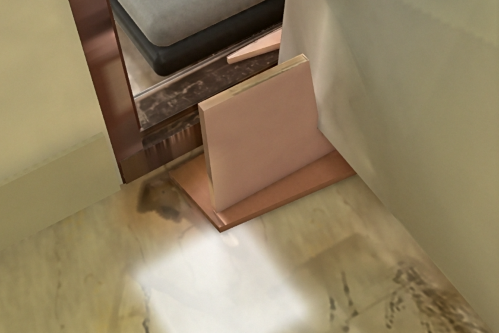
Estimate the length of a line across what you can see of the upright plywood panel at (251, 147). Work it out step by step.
Real size ≈ 31.2 cm
Opposite edges: (173, 181), (318, 118)
Apparent size = √((318 - 173)² + (181 - 118)²) = 158 px
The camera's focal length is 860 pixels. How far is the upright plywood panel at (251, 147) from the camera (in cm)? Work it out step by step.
Depth = focal length × real size / apparent size = 860 × 31.2 / 158 = 169.8 cm
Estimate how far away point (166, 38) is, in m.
1.74
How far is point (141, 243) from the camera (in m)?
1.62
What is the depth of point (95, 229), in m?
1.65
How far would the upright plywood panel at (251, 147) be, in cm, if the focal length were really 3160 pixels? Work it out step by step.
Depth = focal length × real size / apparent size = 3160 × 31.2 / 158 = 624.0 cm
